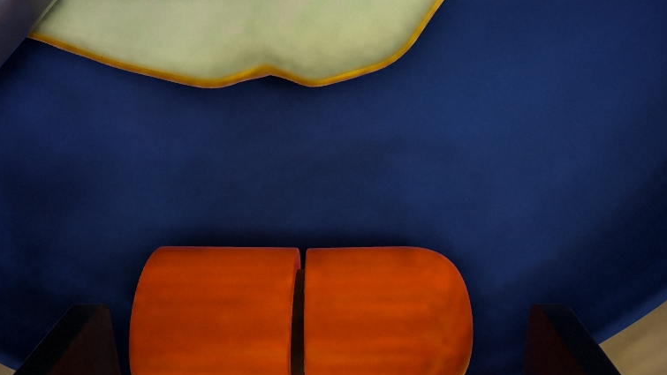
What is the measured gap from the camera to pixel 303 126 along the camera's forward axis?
0.118 meters

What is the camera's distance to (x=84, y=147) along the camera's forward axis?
4.66 inches

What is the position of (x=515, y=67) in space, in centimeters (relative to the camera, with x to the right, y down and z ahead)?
(4.1, -2.7, 11.6)

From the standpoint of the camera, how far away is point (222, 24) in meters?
0.093

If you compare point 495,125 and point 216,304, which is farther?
point 495,125

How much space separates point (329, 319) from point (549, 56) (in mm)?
76

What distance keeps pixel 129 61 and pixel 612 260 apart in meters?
0.114

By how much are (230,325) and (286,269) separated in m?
0.015

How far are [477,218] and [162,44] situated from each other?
80 millimetres

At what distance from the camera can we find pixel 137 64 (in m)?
0.095

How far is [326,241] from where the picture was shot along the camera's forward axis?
12.4 cm

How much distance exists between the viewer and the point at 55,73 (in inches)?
4.52

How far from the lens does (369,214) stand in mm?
123

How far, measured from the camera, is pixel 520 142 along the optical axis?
0.119 m

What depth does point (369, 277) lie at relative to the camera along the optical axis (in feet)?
0.329

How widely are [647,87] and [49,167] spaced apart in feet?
0.457

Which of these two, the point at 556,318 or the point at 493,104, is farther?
the point at 493,104

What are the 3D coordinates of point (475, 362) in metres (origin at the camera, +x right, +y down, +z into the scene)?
(0.033, 0.041, 0.118)

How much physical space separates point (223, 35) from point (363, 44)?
0.026 metres

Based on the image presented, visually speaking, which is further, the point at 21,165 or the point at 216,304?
the point at 21,165

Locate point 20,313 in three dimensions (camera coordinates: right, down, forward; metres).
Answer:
(-0.072, 0.029, 0.119)
